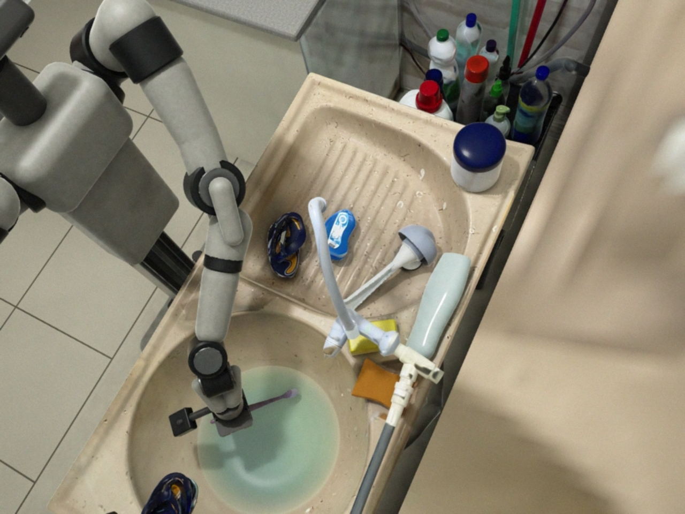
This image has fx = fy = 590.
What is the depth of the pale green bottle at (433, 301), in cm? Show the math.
Real size: about 6.5 cm
Opposite edges: (422, 296), (453, 310)
Size in the image = sqrt((453 - 422)^2 + (310 - 296)^2) = 34 px
Depth = focal length * real size / size in the image = 590 * 6.5 / 34 = 112.8 cm
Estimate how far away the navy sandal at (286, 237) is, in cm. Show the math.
Real size: about 13.4 cm
Opposite edges: (275, 274), (294, 212)
Size in the image = sqrt((294 - 275)^2 + (274 - 212)^2) = 65 px
Depth = focal length * real size / size in the image = 590 * 13.4 / 65 = 121.6 cm
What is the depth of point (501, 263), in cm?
206.3
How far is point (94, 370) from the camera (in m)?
2.077
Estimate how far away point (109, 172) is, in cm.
98.5
